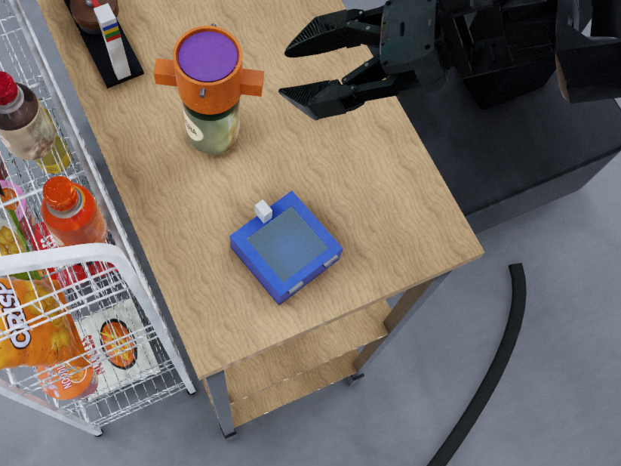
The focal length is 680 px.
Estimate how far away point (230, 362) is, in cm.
78.8
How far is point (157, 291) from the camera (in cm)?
177.5
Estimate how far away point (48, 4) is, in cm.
91.9
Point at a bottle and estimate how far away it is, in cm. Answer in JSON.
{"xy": [28, 135], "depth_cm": 87.0}
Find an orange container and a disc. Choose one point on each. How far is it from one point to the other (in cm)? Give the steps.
Orange container: pixel (229, 94), depth ≈ 74.3 cm
Disc: pixel (213, 64), depth ≈ 72.3 cm
Difference across the image ≈ 3.0 cm
Depth difference = 74.3 - 72.3 = 2.0 cm
Distance = √(difference across the image² + depth difference²) = √(3.0² + 2.0²) = 3.6 cm
